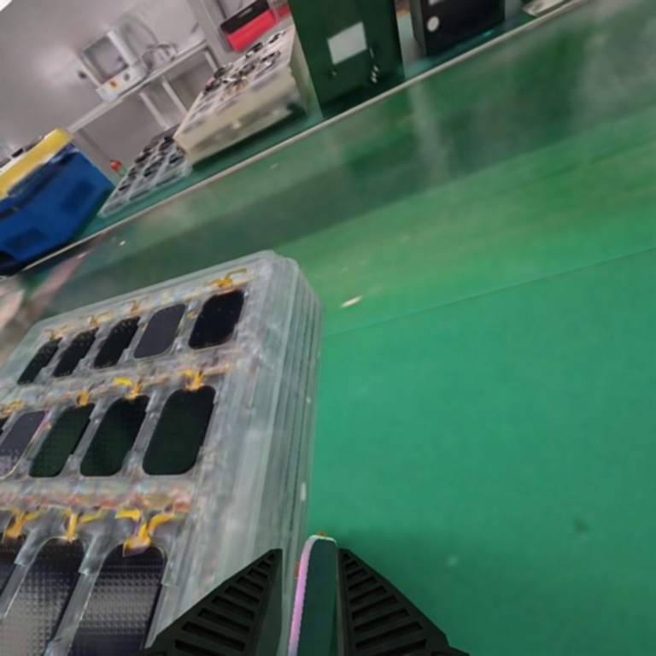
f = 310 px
| the clear tray located at (218, 518) depth | 122mm |
| the point at (124, 194) → the clear tray located at (218, 518) length | 769mm |
| measured depth of the watch screen located at (318, 638) | 127mm |
| deeper of the point at (485, 5) and the point at (332, 563) | the point at (485, 5) |
| distance camera to the point at (140, 413) | 179mm |
| measured depth of the point at (124, 194) | 673mm |
| the watch screen located at (318, 638) distance from the point at (55, 175) | 892mm |
| camera depth of the point at (276, 111) | 539mm |
